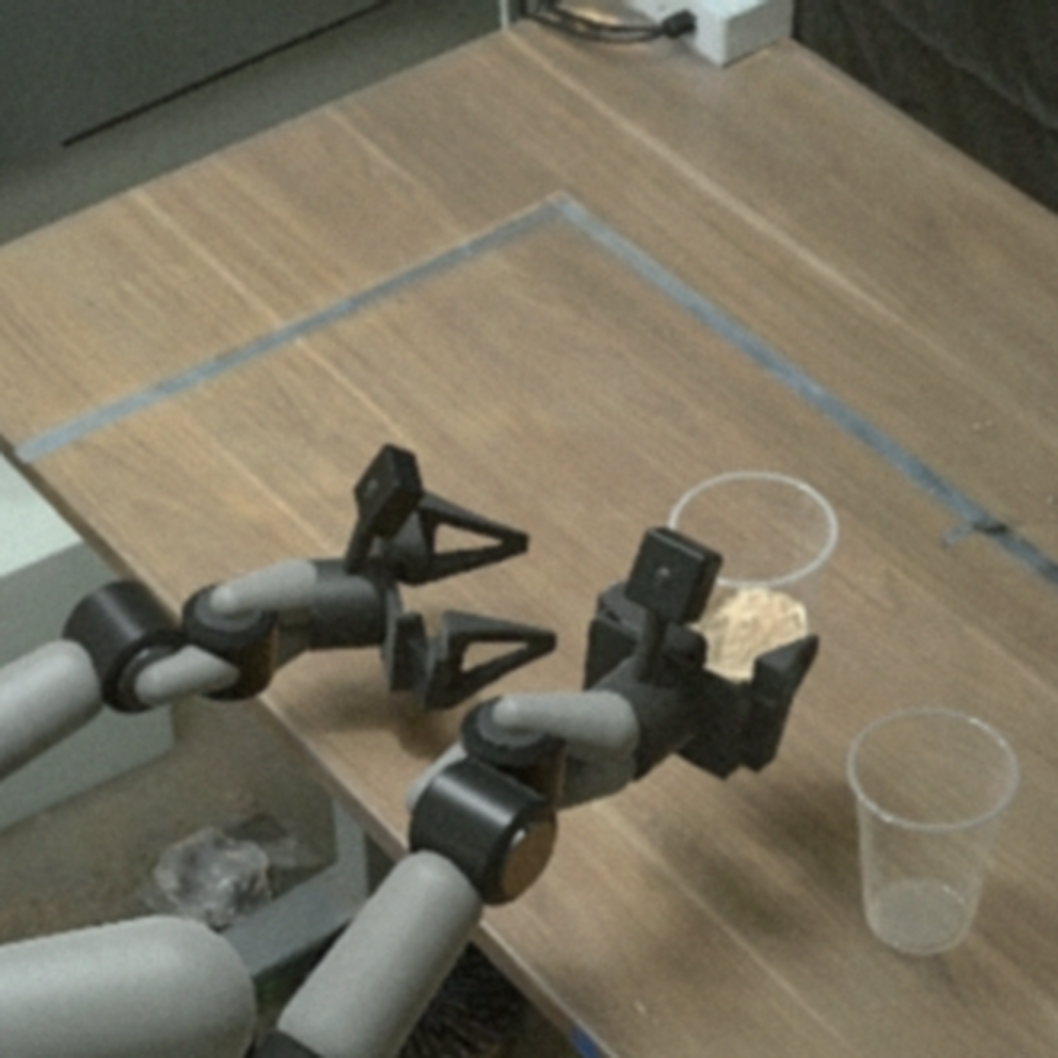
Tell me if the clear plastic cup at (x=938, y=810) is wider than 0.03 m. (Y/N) Y
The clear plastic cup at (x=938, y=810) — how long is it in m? 0.14
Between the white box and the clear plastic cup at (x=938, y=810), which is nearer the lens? clear plastic cup
